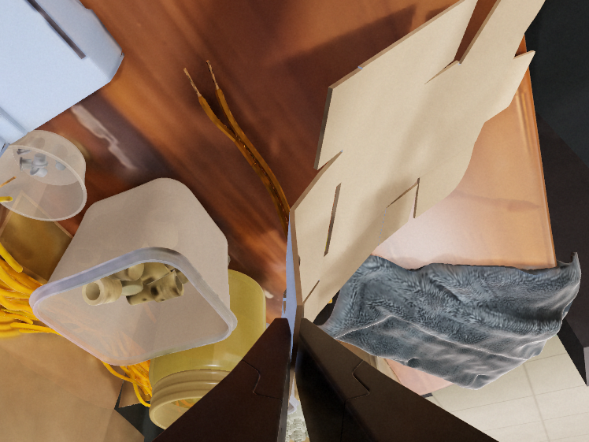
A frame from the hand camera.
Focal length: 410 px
The estimated depth of the cardboard blank seen at [373, 106] from the camera is 14.3cm.
The camera is separated from pixel [350, 201] by 17.5cm.
With pixel [393, 200] set to zero depth, the grey towel seen at [426, 305] sits at 16.4cm.
Of pixel [300, 309] and pixel [434, 346], the camera is farther from pixel [434, 346].
Of pixel [279, 195] and pixel [298, 274], the one with the larger depth is pixel [279, 195].
The depth of pixel [69, 105] is 21.1cm.
distance from the grey towel seen at [426, 305] to the cardboard blank seen at [373, 106] is roughly 29.5cm
